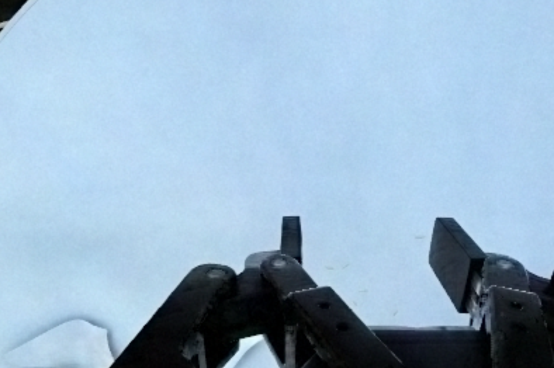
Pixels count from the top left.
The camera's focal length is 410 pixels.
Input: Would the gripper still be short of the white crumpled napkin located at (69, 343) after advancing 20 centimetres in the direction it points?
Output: No.
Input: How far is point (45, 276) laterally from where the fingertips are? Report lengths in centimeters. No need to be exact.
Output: Left 22 centimetres.
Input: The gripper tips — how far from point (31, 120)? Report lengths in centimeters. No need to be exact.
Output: About 24 centimetres.
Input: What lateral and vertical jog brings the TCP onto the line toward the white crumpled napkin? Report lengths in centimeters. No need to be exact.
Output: Left 22 centimetres / down 16 centimetres.
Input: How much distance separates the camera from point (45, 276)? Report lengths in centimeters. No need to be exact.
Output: About 32 centimetres.
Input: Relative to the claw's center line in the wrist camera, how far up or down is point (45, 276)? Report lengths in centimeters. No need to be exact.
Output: Down 10 centimetres.
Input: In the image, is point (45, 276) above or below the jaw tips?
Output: Below.
